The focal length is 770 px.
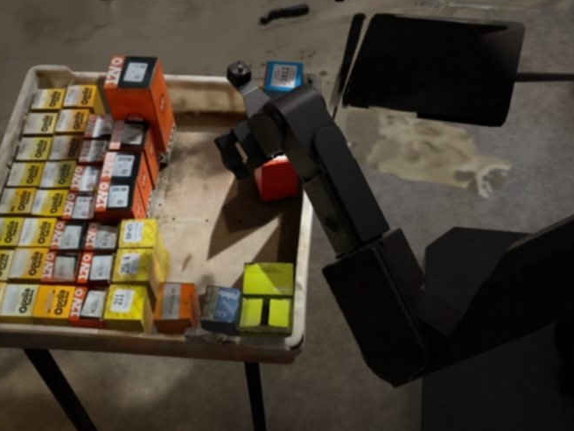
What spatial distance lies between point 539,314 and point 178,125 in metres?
0.809

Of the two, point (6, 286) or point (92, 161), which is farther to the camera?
point (92, 161)

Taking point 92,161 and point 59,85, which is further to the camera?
point 59,85

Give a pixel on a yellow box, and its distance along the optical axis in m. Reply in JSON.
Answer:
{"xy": [78, 96], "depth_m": 1.377}

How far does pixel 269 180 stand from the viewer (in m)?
1.288

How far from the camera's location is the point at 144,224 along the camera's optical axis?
1.191 metres

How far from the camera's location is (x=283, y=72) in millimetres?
1333

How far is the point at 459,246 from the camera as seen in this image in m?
1.706

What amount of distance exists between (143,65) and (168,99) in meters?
0.094

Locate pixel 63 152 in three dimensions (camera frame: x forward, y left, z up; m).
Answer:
(1.301, 0.378, 0.106)

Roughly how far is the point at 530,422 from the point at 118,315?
834 mm

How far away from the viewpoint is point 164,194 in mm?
1351

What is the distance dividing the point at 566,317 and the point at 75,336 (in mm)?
937

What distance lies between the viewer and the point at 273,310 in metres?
1.110

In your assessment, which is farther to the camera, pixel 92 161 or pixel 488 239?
pixel 488 239

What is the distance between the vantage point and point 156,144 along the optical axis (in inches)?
52.93

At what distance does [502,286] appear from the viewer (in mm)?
875

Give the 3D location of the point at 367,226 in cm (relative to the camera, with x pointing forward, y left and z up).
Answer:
(94.9, -9.8, -1.3)
